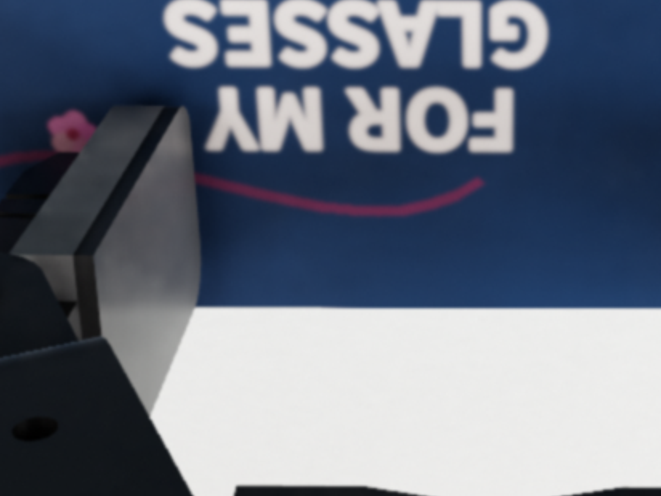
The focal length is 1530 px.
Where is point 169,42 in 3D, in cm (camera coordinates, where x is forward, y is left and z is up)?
(15.3, 1.6, 2.0)

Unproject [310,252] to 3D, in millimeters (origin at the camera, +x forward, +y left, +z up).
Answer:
(162, 2, 0)

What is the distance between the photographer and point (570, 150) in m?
0.154

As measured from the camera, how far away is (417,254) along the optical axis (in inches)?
6.34

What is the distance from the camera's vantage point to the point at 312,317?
78.60 inches

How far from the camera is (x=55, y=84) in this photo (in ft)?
0.512

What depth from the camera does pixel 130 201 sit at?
133 millimetres

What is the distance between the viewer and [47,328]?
0.110 m

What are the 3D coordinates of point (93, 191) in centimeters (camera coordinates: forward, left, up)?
(13.4, 2.0, 0.5)

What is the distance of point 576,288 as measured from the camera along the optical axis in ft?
0.529

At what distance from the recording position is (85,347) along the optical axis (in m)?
0.097

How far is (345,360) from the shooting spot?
210.5 centimetres
